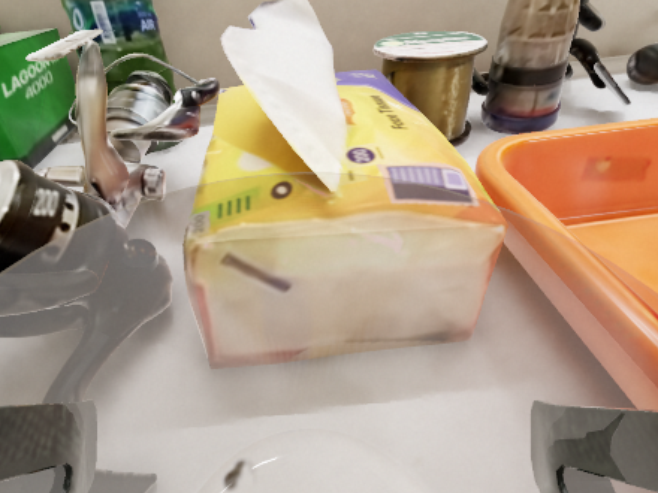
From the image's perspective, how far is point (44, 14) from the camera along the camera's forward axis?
1.118 feet

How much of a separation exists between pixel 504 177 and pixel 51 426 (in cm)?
16.7

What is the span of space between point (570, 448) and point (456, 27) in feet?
1.449

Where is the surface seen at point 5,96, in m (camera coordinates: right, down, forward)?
(-0.245, -0.114, 0.275)

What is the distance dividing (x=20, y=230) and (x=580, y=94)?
420 mm

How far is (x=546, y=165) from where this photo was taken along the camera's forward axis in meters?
0.198

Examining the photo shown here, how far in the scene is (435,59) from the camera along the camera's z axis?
0.804 ft

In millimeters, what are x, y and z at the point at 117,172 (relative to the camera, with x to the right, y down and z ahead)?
(-108, -39, 190)

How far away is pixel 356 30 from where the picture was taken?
0.394 m

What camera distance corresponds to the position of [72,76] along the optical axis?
1.199ft

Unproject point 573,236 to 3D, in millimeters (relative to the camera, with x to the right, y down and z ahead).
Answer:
(79, -4, 134)

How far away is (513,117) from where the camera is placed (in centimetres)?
29.3

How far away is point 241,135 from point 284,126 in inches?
2.27

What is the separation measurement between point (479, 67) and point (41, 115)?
0.436 metres

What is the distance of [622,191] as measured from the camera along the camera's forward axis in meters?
0.210

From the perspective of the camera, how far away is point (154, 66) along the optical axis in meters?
0.282

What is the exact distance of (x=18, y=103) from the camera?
288 millimetres
